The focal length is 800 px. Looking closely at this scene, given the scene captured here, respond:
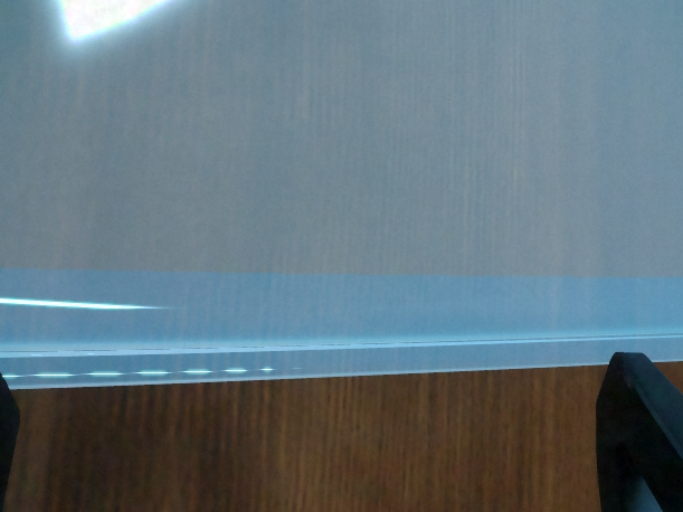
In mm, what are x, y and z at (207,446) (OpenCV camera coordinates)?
(-29, 41, 174)

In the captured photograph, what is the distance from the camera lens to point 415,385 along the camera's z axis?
0.195 metres

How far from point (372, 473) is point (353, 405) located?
1.7 centimetres

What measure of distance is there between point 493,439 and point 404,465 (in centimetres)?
2.6

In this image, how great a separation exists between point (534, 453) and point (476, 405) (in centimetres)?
2.2

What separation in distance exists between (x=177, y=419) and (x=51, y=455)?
26 millimetres

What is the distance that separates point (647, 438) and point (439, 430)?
97 mm

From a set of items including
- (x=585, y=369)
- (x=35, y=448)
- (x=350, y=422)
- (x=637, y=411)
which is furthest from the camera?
(x=585, y=369)

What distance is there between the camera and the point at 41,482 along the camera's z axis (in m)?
0.160

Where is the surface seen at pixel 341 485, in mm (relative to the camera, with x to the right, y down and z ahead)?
(0, 53, 185)

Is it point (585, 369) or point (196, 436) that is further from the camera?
point (585, 369)

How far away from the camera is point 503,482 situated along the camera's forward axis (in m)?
0.203

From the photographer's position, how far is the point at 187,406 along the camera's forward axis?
0.566ft

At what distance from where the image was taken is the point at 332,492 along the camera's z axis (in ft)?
0.604

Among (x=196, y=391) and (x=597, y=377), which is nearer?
(x=196, y=391)

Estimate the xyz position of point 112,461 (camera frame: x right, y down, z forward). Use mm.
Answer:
(-47, 42, 166)

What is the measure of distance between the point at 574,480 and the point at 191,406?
0.106m

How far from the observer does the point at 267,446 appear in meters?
0.179

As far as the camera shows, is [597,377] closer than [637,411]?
No

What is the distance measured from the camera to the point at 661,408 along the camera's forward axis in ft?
0.343

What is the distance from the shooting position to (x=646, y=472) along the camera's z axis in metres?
0.104

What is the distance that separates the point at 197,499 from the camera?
172 mm

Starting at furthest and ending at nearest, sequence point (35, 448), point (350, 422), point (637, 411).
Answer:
1. point (350, 422)
2. point (35, 448)
3. point (637, 411)
